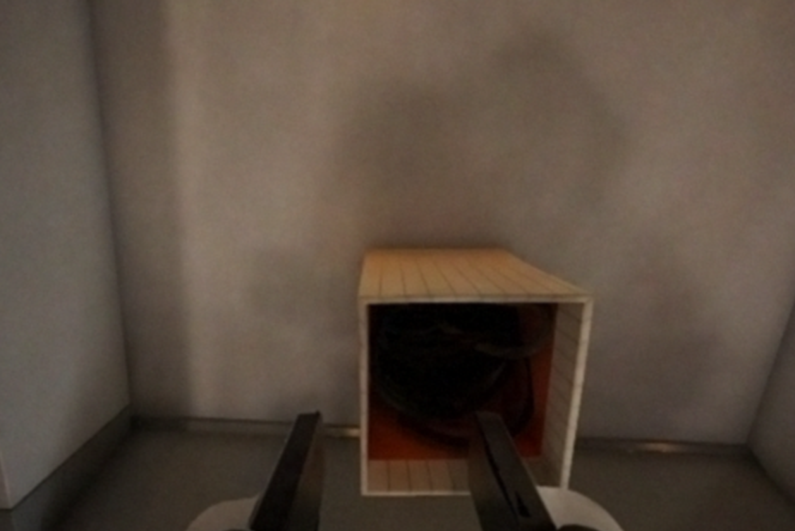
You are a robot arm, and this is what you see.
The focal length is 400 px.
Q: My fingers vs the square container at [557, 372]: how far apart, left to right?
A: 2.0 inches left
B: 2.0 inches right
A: B
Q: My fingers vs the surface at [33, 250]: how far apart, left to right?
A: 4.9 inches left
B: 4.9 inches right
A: A
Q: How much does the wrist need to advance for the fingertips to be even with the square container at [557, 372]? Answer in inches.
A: 0.9 inches
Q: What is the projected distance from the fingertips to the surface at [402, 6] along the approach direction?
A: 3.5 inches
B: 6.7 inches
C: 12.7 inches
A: A
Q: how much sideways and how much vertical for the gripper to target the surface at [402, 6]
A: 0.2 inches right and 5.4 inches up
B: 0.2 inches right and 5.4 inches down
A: A
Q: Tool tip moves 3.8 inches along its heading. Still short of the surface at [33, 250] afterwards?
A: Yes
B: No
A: B
